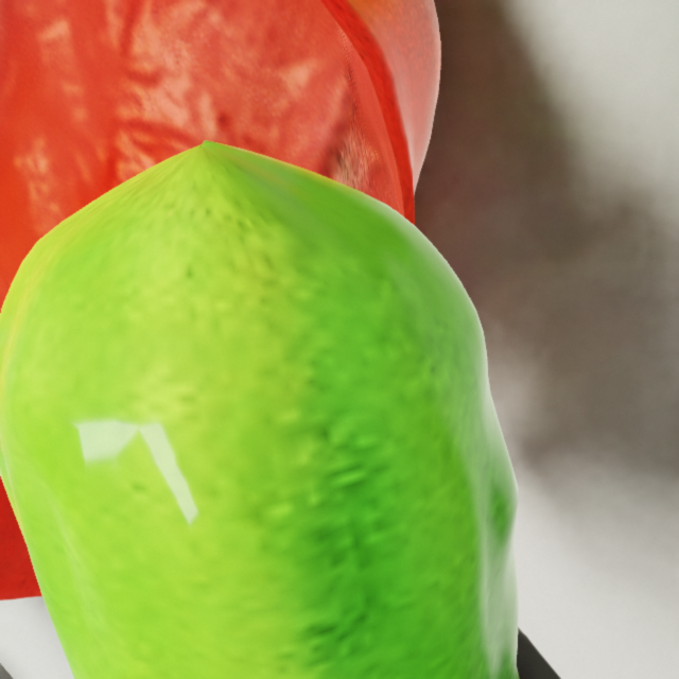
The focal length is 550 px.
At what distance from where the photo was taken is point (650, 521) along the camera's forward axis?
0.569 feet

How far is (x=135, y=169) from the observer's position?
0.653 feet

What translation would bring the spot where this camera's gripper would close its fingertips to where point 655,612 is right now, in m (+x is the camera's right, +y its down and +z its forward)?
(0.106, 0.038, 0.092)

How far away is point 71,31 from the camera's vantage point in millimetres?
187

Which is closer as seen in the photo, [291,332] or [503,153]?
[291,332]

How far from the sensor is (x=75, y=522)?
3.7cm

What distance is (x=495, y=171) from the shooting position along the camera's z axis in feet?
0.494

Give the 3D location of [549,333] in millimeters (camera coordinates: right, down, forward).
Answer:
(61, -2, 163)

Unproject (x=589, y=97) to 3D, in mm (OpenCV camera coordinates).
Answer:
(61, -59, 135)

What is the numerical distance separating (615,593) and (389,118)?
0.603 feet

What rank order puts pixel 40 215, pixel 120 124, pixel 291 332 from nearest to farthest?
1. pixel 291 332
2. pixel 120 124
3. pixel 40 215

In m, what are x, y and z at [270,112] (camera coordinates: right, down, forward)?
(-0.021, -0.069, 0.168)

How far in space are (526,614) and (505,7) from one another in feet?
0.661

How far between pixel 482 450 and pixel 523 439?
0.471 feet

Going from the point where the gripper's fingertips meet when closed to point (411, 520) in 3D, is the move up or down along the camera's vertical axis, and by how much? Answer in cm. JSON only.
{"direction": "up", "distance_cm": 4.0}

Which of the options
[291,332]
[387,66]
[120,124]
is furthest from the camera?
[120,124]

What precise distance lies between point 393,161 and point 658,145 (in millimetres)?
83

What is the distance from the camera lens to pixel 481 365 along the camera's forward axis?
0.048m

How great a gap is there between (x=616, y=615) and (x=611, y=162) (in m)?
0.153

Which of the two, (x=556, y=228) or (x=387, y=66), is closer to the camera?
(x=387, y=66)

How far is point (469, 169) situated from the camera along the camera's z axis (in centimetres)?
15.3

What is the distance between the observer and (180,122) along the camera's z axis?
18.3cm

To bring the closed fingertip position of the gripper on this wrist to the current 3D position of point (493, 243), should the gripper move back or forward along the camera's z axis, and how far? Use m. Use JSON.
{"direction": "forward", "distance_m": 0.064}

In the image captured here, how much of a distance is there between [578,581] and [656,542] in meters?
0.032

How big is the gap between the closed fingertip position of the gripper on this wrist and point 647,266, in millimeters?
119

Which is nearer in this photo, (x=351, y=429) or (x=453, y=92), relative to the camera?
(x=351, y=429)

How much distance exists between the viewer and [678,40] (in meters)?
0.124
